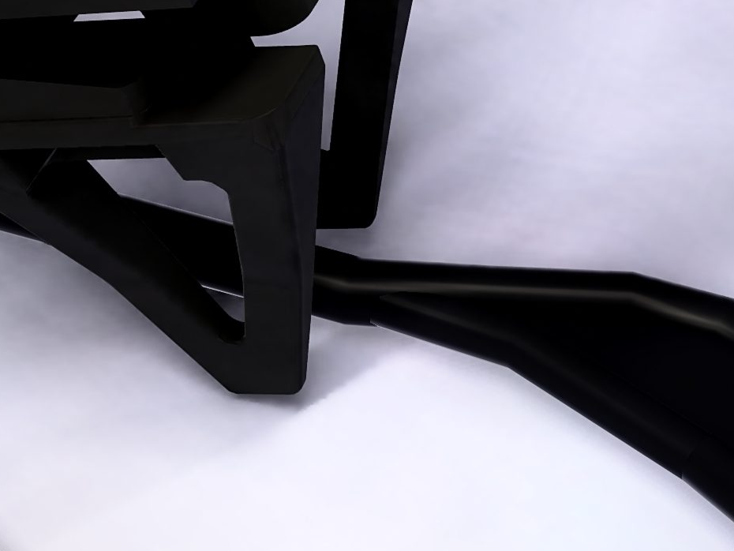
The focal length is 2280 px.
depth from camera for point (x=346, y=63)
Use m. Digits only. 0.415
How far does the camera sit from the black hanger at (x=617, y=369)? Use m. Digits only. 0.406
Depth reading at point (x=390, y=8)? Use m. Digits only. 0.404
Point (x=595, y=411) to point (x=346, y=63), how far? Use m. Digits only. 0.078
What's the camera's distance to point (x=169, y=226)? Use m. Digits only. 0.424
So how far away from us is point (x=595, y=411) in this picture? Use m. Digits only. 0.401
i need the depth for point (x=15, y=110)
Use m. Digits only. 0.352
